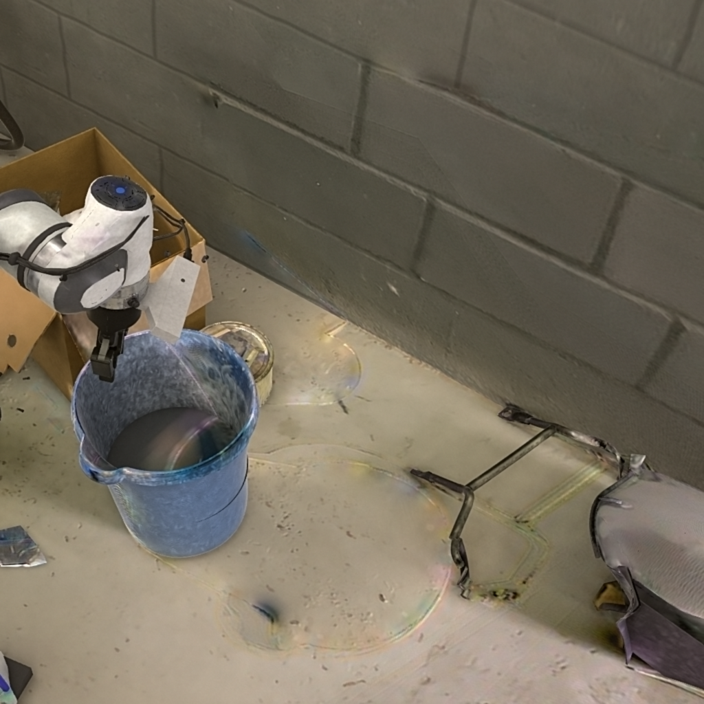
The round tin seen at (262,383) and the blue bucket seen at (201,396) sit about 0.16 meters from each other.
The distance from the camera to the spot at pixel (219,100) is 2.03 meters.
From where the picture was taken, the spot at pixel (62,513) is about 1.93 meters away.
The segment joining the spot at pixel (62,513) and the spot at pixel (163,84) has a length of 0.78 meters.
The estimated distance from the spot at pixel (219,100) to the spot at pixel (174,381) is 0.51 meters.
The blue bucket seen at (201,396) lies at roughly 1.91 meters from the camera.
